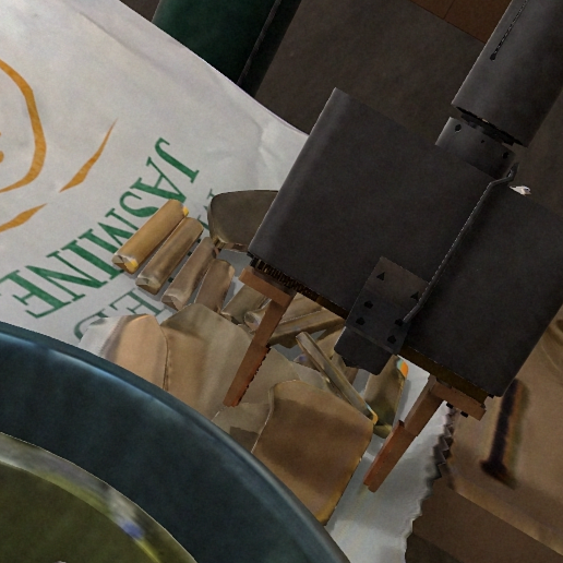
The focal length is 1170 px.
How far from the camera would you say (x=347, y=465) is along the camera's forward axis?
0.599m

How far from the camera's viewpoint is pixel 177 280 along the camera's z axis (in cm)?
69.8

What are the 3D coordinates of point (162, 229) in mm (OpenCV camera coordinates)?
(-74, -32, 729)

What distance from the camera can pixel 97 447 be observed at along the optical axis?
490 mm

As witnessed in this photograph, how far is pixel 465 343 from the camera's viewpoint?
54.7 cm

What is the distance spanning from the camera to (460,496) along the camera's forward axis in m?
0.607

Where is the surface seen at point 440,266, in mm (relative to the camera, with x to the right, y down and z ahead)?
(73, -7, 538)

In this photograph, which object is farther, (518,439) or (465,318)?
(518,439)

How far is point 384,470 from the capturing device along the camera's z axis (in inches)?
22.58

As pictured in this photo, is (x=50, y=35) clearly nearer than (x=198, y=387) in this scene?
No

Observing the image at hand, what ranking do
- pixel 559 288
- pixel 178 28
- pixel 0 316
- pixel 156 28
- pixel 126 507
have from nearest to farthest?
pixel 126 507, pixel 559 288, pixel 0 316, pixel 156 28, pixel 178 28

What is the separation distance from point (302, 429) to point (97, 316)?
0.445ft

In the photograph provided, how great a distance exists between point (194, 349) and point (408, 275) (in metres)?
0.147

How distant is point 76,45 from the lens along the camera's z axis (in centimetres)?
82.7

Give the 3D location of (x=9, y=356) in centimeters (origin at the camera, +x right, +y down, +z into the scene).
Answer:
(-11.1, 3.0, 47.4)

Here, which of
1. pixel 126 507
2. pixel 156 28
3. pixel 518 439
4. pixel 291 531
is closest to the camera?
pixel 126 507

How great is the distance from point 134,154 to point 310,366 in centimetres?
20.9

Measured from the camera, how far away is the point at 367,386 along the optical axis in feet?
2.259

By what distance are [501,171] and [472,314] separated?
68 millimetres

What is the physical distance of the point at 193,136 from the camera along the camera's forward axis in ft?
2.722

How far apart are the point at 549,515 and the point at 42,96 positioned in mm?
425

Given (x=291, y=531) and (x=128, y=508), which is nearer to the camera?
(x=128, y=508)

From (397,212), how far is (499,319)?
68 mm
